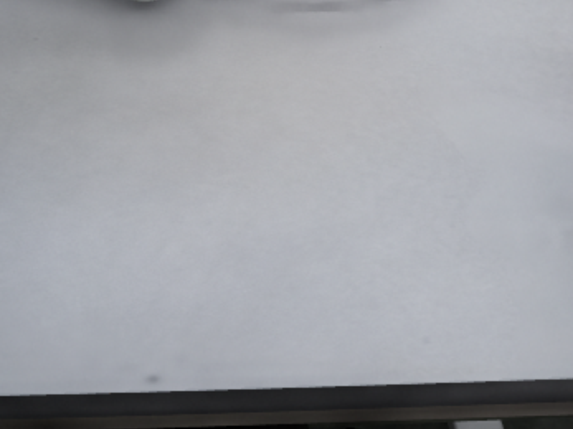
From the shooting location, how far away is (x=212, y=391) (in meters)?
0.17

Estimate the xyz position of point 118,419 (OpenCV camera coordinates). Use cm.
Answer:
(-4.9, 5.9, 18.1)

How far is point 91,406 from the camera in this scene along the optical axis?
0.17 meters

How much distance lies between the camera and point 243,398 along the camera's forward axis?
0.17 metres

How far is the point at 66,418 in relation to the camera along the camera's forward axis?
0.578ft

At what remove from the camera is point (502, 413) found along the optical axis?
0.20m

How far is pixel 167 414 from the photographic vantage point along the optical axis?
0.18 meters

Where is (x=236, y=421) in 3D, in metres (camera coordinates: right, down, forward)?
(-0.015, 0.062, 0.190)

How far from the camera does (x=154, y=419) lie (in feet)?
0.60

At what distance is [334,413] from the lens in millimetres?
191

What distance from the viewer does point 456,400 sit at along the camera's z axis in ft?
0.61
